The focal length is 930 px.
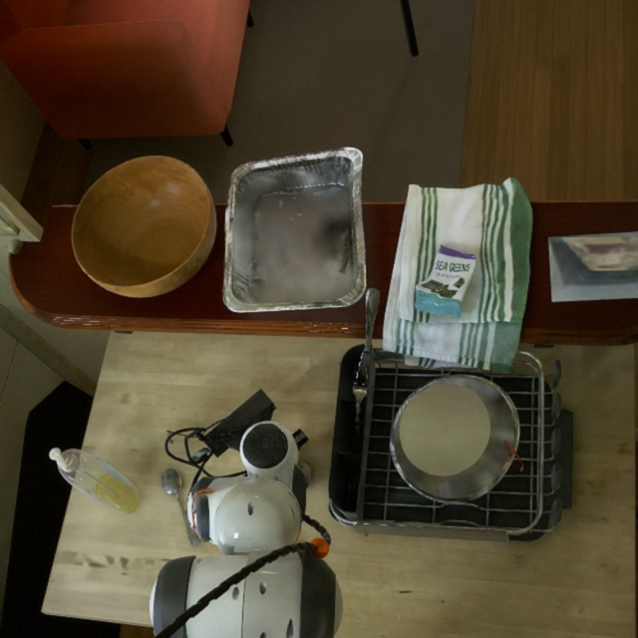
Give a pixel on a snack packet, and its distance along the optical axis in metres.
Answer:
[448, 281], 1.609 metres

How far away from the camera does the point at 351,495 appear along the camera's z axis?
164.1cm

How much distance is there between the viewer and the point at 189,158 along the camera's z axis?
3.296m

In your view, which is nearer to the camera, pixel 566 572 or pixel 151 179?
pixel 566 572

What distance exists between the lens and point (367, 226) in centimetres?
174.9

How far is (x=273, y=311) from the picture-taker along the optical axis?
1720 millimetres

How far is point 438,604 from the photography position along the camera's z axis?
158.5 centimetres

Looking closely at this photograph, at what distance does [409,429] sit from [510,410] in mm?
179

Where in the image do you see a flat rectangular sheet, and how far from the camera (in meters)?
(611, 274), 1.598 meters

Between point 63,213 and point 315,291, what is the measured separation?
1.936 feet

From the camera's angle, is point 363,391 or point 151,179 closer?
point 363,391

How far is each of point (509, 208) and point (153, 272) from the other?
0.688 meters

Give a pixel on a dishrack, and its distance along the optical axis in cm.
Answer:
[489,531], 149.8 cm

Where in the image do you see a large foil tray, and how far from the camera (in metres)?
[329, 266], 1.729 metres

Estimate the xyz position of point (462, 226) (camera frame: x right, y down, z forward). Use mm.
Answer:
(260, -168, 1688)

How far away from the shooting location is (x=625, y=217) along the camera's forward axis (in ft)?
5.372

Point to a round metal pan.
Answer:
(473,437)

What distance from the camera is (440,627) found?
1.568m

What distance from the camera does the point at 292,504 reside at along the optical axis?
3.795 feet

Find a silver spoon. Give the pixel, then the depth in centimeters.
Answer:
(172, 480), 178.0 centimeters

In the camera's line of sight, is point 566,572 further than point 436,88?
No

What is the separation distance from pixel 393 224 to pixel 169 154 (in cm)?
177.2

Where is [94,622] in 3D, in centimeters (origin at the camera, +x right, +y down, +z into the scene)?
(-60.5, 81.7, 250.0)
